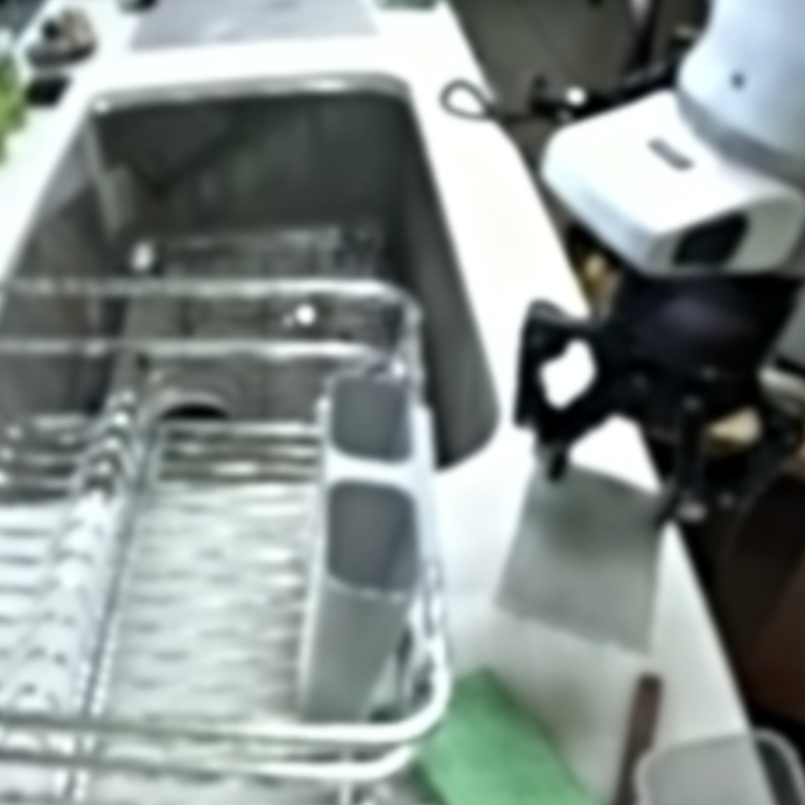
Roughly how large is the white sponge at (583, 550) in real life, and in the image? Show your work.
Physical size ≈ 7.1 cm
Opposite edges: (515, 530), (657, 572)
Apparent size = √((657 - 515)² + (572 - 530)²) = 148 px
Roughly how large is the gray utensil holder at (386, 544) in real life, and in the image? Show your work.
Physical size ≈ 18.2 cm
Opposite edges: (366, 720), (379, 375)
Apparent size = √((379 - 366)² + (720 - 375)²) = 345 px
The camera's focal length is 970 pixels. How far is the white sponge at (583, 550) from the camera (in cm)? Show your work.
Depth = focal length × physical size / apparent size = 970 × 7.1 / 148 = 46.5 cm
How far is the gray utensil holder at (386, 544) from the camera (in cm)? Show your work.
Depth = focal length × physical size / apparent size = 970 × 18.2 / 345 = 51.2 cm
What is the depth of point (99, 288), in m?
0.594
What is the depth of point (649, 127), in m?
0.331
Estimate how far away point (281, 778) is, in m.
0.380
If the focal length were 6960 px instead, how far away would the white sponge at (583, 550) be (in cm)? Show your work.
Depth = focal length × physical size / apparent size = 6960 × 7.1 / 148 = 333.9 cm
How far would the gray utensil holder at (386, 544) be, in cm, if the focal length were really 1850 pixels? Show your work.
Depth = focal length × physical size / apparent size = 1850 × 18.2 / 345 = 97.6 cm
